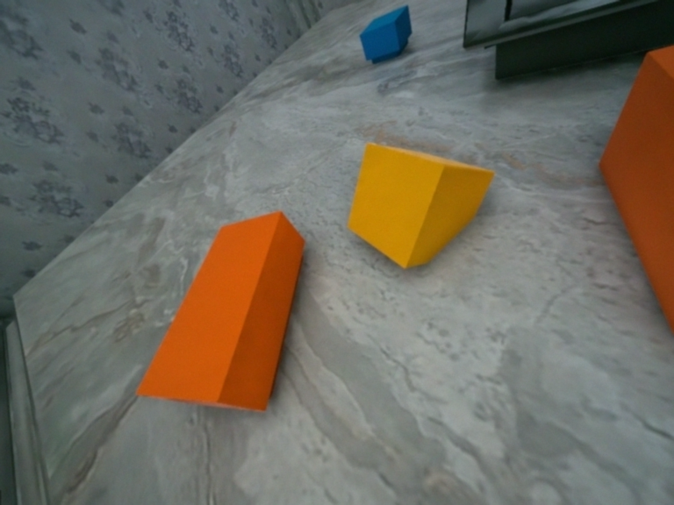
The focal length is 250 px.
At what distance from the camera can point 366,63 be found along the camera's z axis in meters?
0.232

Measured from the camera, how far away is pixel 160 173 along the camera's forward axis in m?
0.302

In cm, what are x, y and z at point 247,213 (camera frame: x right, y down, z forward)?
(-5.7, -2.5, 15.5)

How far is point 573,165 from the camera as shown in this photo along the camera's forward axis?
84 millimetres

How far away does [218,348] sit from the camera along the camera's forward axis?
0.219 feet

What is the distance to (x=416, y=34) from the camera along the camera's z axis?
0.223m

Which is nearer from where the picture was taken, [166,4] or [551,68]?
[551,68]

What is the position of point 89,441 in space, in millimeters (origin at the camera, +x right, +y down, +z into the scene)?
(-98, 75, 98)

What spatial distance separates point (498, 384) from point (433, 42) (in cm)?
24.4

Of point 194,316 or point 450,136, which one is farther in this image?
point 450,136

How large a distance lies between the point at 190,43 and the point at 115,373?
0.487 m

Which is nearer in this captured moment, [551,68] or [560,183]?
[560,183]

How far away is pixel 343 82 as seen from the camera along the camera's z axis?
226 mm

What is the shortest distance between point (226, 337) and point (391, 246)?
56mm

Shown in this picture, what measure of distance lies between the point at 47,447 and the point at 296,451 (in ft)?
0.402

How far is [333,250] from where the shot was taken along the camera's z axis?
106 mm

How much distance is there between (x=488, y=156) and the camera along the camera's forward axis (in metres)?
0.102
